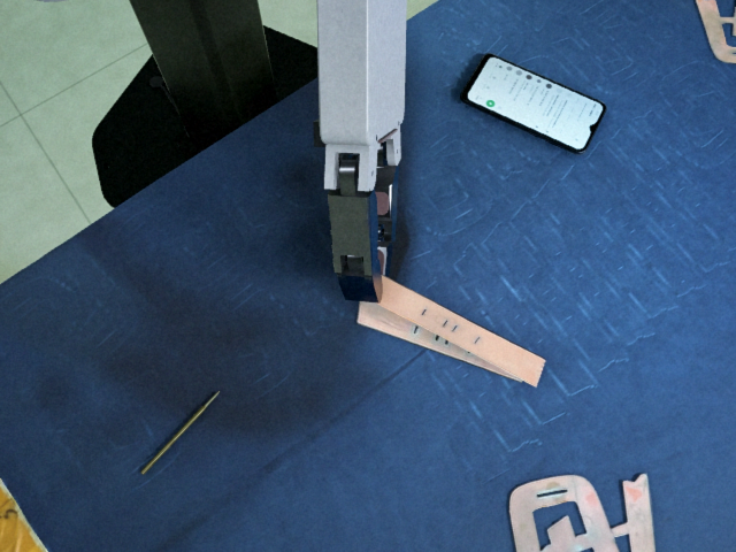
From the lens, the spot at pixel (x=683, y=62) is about 79 cm away.
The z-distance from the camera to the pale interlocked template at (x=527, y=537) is 59 cm.
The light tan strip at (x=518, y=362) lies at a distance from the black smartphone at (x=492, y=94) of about 32 cm.
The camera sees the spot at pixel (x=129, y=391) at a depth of 64 cm.
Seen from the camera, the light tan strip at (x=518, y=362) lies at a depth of 62 cm.
